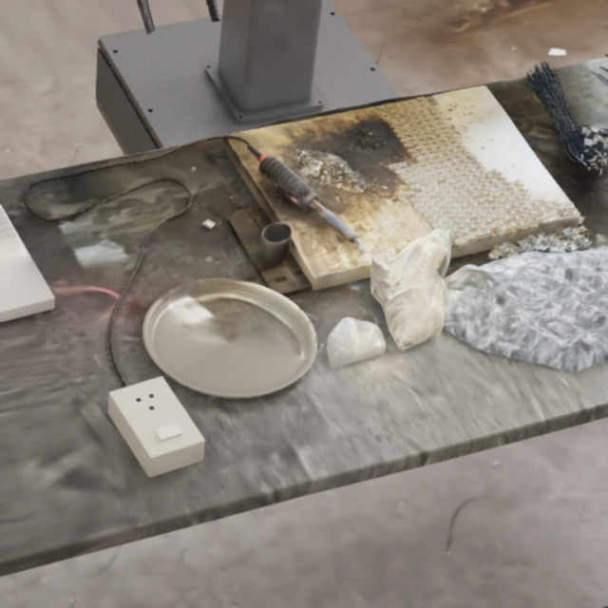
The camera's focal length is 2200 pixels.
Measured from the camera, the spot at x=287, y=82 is 429 centimetres away.
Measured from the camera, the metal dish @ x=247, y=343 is 327 centimetres away.
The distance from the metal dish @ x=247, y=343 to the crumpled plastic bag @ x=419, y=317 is 26 centimetres.
